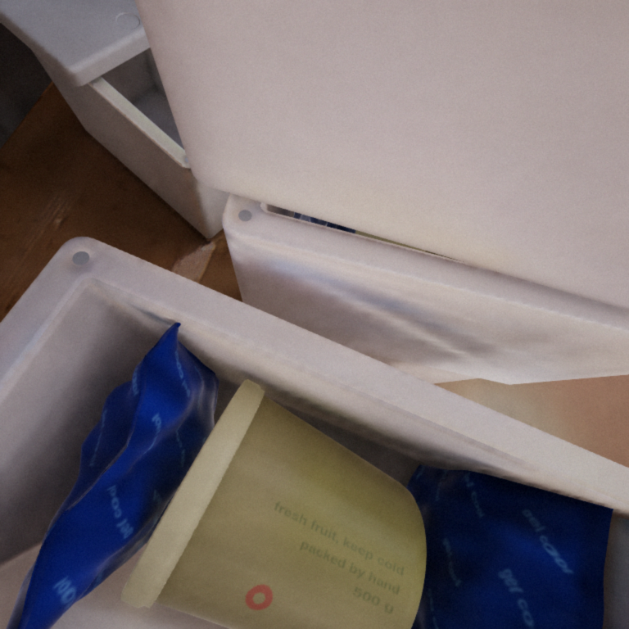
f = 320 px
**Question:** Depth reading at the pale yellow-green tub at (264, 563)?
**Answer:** Seen from the camera, the pale yellow-green tub at (264, 563) lies at a depth of 0.128 m.

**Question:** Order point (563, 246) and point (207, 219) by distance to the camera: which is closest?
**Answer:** Point (563, 246) and point (207, 219) differ in depth, and the closer of them is point (563, 246).

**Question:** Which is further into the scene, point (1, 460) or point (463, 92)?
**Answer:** Seen from the camera, of point (1, 460) and point (463, 92) the further one is point (1, 460).

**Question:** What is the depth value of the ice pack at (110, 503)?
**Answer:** The distance from the camera to the ice pack at (110, 503) is 0.115 m.

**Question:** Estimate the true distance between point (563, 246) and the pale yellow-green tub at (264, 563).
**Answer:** Taking depth into account, point (563, 246) and the pale yellow-green tub at (264, 563) are 0.164 m apart.

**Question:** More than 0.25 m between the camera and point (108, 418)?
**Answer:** no

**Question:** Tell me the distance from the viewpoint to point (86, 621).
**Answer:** From the lens, point (86, 621) is about 0.127 m away.

